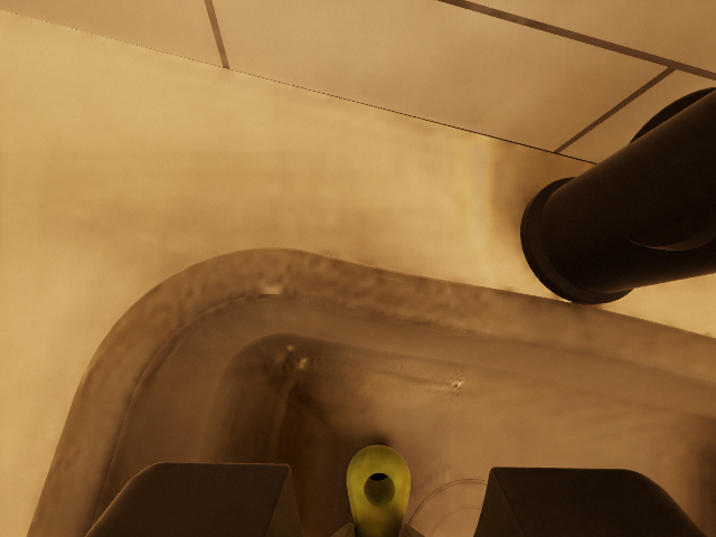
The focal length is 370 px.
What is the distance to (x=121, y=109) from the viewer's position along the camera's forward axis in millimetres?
95

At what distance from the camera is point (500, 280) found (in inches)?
3.93

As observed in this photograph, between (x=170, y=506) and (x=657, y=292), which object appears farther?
(x=657, y=292)

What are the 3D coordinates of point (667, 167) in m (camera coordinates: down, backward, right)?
(-0.018, -0.064, 0.054)

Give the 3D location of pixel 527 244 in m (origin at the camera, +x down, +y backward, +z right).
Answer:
(-0.007, -0.100, 0.046)

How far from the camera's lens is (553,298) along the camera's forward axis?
101 millimetres

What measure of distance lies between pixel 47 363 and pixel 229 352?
0.162 ft

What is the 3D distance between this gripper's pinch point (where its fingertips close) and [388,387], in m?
0.052

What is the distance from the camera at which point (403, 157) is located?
0.104 m

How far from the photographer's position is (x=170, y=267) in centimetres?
8.8

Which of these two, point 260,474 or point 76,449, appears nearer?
point 260,474

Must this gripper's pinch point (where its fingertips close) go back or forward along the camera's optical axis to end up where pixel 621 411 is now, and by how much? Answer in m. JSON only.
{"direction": "forward", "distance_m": 0.021}

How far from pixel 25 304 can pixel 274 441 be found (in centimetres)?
9.4

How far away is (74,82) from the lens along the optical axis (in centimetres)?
9.5

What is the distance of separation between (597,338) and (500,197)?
0.045m

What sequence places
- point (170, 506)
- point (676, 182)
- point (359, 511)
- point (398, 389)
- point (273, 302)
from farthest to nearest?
point (398, 389) → point (359, 511) → point (273, 302) → point (676, 182) → point (170, 506)

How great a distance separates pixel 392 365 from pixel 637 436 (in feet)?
0.381

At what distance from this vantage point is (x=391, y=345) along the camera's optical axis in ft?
0.400

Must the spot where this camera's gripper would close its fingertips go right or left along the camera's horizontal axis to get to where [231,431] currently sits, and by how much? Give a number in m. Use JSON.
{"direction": "left", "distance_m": 0.053}

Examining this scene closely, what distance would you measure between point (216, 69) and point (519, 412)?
16.9 cm

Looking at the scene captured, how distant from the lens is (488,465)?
15.1cm

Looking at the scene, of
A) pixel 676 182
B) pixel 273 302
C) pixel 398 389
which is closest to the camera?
pixel 676 182

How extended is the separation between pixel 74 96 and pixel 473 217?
110mm

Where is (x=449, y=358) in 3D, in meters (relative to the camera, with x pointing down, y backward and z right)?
(0.033, -0.134, 0.033)

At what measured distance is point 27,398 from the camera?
7.8 centimetres

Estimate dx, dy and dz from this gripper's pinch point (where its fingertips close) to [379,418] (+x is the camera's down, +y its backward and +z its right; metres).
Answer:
(-0.037, -0.014, 0.002)
